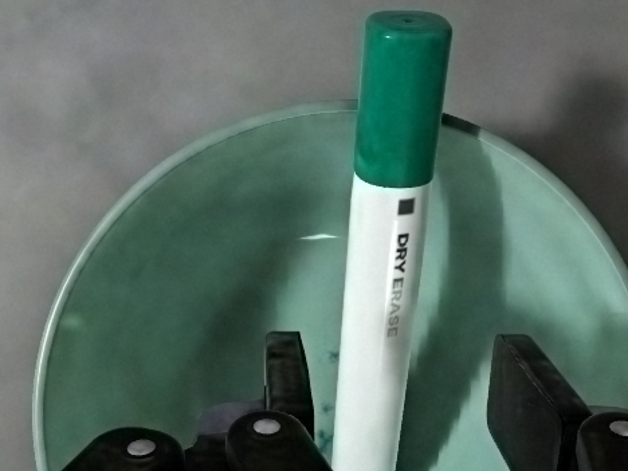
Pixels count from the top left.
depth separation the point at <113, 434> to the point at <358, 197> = 0.072 m
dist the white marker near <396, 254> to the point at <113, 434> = 0.092 m
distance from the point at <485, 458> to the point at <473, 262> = 0.060 m
